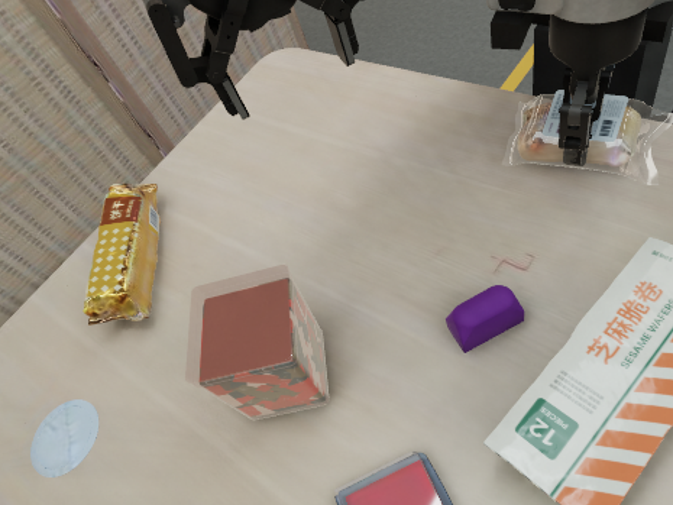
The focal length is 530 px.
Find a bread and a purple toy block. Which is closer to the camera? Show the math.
Bread: at (631, 145), depth ≈ 51.1 cm
Purple toy block: at (471, 332), depth ≈ 45.4 cm
Compare the depths: 45.4 < 51.1
Closer: purple toy block
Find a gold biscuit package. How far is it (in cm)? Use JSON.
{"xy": [126, 266], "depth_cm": 58.2}
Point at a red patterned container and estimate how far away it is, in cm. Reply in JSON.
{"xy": [262, 342], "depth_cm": 40.4}
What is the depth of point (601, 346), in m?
0.396
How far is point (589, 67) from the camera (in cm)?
45.3
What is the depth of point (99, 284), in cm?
56.8
